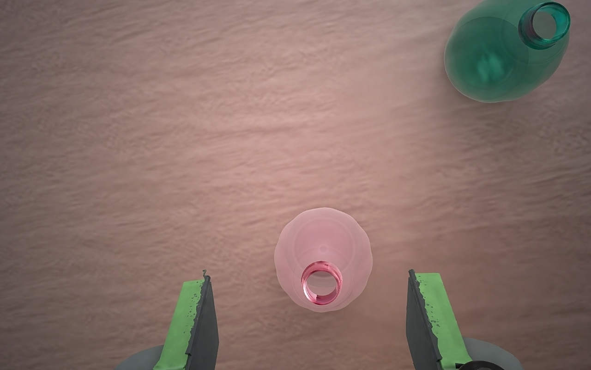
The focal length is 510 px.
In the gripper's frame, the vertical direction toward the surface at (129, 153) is down.
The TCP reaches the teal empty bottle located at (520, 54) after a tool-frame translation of 14.4 cm right, 3.2 cm up and 22.1 cm forward.
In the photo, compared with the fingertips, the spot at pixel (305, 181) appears higher.
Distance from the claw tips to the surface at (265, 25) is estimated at 35.9 cm.
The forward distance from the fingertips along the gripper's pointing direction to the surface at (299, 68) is 34.0 cm.
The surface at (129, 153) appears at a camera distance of 48.5 cm.
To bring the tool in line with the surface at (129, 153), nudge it left.
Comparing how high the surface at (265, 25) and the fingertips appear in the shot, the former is higher.
